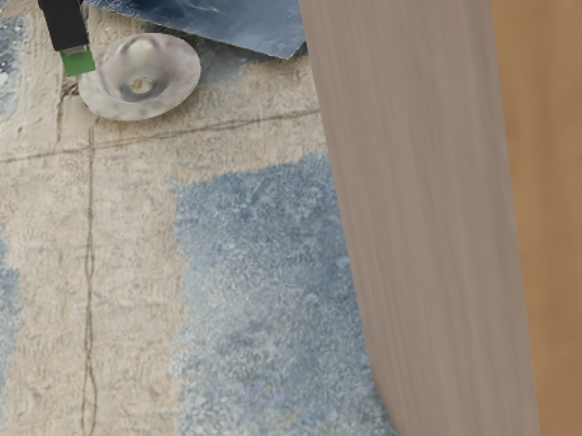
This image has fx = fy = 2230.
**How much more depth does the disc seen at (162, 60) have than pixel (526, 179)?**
92.3 centimetres

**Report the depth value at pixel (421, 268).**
117.0 centimetres

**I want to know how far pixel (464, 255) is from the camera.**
103.2 centimetres

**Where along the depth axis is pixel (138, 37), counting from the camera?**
181.6 centimetres

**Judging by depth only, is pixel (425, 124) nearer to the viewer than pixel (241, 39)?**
yes

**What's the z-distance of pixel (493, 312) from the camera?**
100.6 centimetres

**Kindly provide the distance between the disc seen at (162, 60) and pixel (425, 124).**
80.1 centimetres

